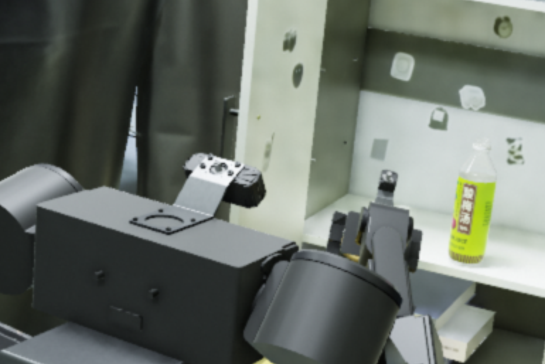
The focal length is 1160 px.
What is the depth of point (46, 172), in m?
1.321
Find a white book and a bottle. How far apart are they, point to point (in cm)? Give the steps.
White book: at (469, 337), depth ≈ 194.8 cm
Bottle: at (480, 180), depth ≈ 185.4 cm
Gap in the image plane ≈ 26.3 cm
Depth gap = 194.8 - 185.4 = 9.4 cm
Straight-line distance = √(gap in the image plane² + depth gap²) = √(26.3² + 9.4²) = 27.9 cm
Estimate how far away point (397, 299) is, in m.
1.144
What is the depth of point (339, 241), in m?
1.764
